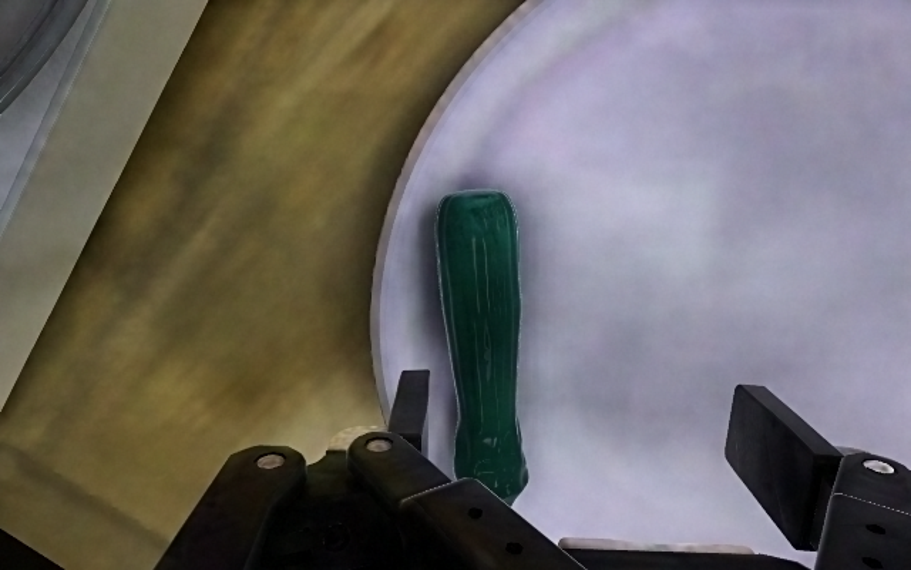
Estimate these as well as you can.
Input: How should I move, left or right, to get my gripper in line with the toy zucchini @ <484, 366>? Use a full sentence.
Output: Compared with the jaws, the toy zucchini @ <484, 366> is off to the left.
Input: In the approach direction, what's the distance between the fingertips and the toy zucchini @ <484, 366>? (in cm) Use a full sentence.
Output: Ignoring sideways offset, the toy zucchini @ <484, 366> is ahead of the fingertips along the gripper's pointing direction by 1.8 cm.
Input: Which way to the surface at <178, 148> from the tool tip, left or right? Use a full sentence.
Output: Relative to the gripper, the surface at <178, 148> is on the left.
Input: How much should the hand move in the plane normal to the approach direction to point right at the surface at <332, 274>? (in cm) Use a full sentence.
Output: The alignment correction needed for the surface at <332, 274> in the gripper's own frame is 7.5 cm to the left and 2.1 cm up.
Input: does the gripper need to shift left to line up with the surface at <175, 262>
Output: yes
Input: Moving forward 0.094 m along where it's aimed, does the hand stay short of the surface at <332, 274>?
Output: no
